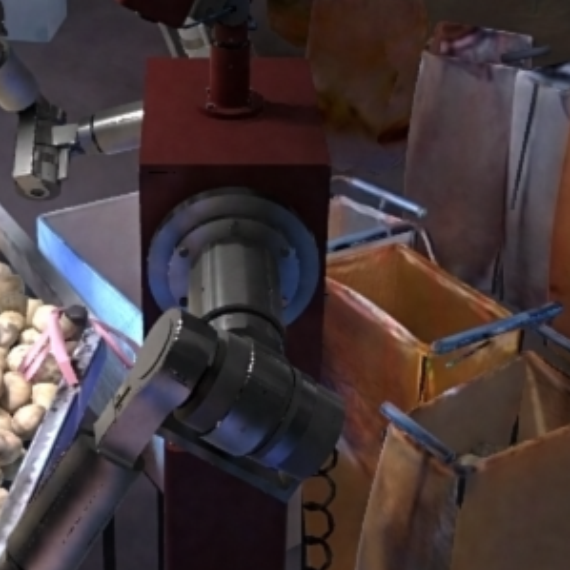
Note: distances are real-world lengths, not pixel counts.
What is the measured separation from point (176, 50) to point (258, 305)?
0.649 m

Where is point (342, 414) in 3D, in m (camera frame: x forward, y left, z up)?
(1.031, -0.044, -0.100)

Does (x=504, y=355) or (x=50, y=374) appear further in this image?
(x=504, y=355)

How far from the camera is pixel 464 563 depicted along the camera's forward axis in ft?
5.668

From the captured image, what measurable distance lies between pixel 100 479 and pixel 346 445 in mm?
1170

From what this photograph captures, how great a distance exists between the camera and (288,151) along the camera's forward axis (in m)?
1.205

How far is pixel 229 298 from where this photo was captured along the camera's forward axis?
1.075 m

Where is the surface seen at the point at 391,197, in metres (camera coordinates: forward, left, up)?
(2.347, -0.190, 0.157)

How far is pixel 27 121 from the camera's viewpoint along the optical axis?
1733mm

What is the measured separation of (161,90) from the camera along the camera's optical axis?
131.9 centimetres

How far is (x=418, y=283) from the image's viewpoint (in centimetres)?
217.0

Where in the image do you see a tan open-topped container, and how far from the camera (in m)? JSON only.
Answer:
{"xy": [485, 559], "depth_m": 1.749}

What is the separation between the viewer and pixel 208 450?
40.35 inches

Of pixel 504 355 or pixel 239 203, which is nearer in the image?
pixel 239 203

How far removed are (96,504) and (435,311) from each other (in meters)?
1.214

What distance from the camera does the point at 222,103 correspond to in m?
1.267

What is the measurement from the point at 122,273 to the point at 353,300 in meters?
0.377

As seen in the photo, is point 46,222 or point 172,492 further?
point 46,222
